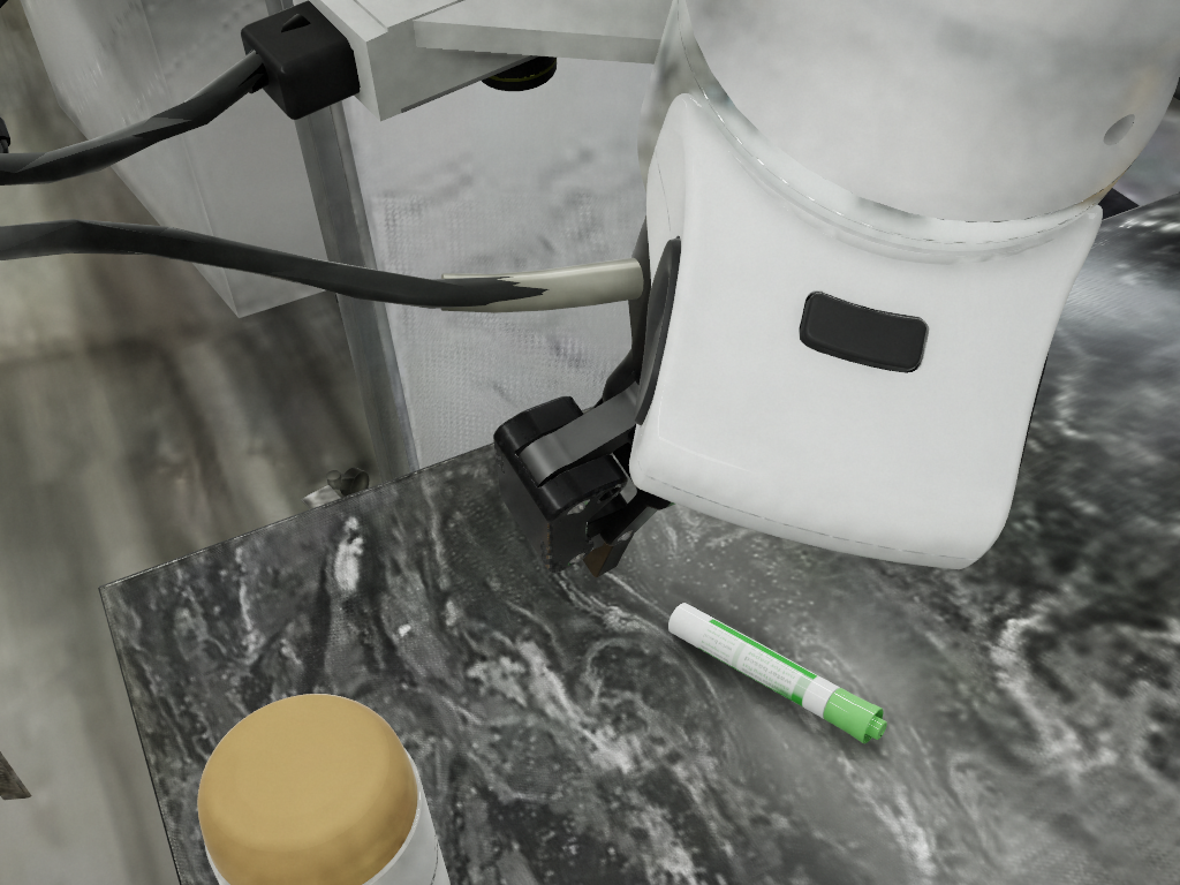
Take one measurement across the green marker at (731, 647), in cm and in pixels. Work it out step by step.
Real size ≈ 9.2 cm
Opposite edges: (671, 614), (828, 701)
Apparent size = √((828 − 671)² + (701 − 614)²) = 179 px
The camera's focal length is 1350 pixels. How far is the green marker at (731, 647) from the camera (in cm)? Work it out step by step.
Distance from the camera = focal length × real size / apparent size = 1350 × 9.2 / 179 = 69.4 cm
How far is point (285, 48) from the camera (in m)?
0.273
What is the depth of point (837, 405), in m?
0.223
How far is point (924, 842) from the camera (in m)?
0.601
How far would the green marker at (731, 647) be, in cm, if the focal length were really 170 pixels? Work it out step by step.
Distance from the camera = focal length × real size / apparent size = 170 × 9.2 / 179 = 8.7 cm
